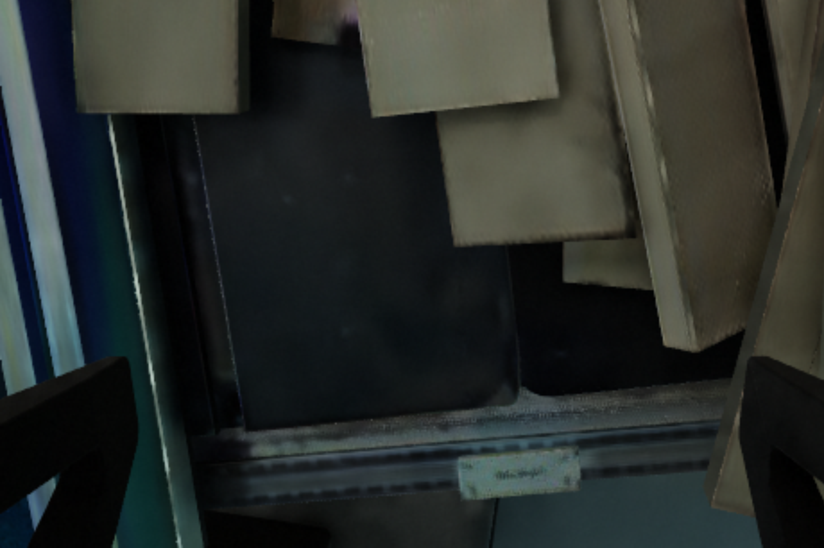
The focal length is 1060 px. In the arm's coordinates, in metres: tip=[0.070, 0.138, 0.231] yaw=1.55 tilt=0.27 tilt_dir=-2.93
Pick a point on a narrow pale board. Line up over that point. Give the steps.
Narrow pale board: pixel (665, 36)
Spot straight below the gripper: (488, 185)
Offset right in the picture ≈ 0.058 m
Offset up in the picture ≈ 0.051 m
Picture right, in the arm's axes = (cos(yaw), sin(yaw)) = (cos(1.55), sin(1.55)) = (0.021, 1.000)
Picture up, in the arm's axes = (-sin(yaw), cos(yaw)) = (-1.000, 0.021)
Move = offset right × picture right + offset up × picture up = 0.058 × (0.021, 1.000) + 0.051 × (-1.000, 0.021) = (-0.050, 0.059) m
New position = tip + move = (0.070, 0.138) + (-0.050, 0.059) = (0.020, 0.197) m
Distance to move = √((-0.050)² + 0.059²) = 0.077 m
Already lined up (within 0.02 m)? 0.077 ≥ 0.02, so no
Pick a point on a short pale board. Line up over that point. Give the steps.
Short pale board: pixel (446, 2)
Spot straight below the gripper: (488, 185)
Offset right in the picture ≈ -0.013 m
Offset up in the picture ≈ 0.062 m
Picture right, in the arm's axes = (cos(yaw), sin(yaw)) = (cos(1.55), sin(1.55)) = (0.021, 1.000)
Picture up, in the arm's axes = (-sin(yaw), cos(yaw)) = (-1.000, 0.021)
Move = offset right × picture right + offset up × picture up = -0.013 × (0.021, 1.000) + 0.062 × (-1.000, 0.021) = (-0.062, -0.012) m
New position = tip + move = (0.070, 0.138) + (-0.062, -0.012) = (0.008, 0.126) m
Distance to move = √((-0.062)² + (-0.012)²) = 0.063 m
Already lined up (within 0.02 m)? 0.063 ≥ 0.02, so no
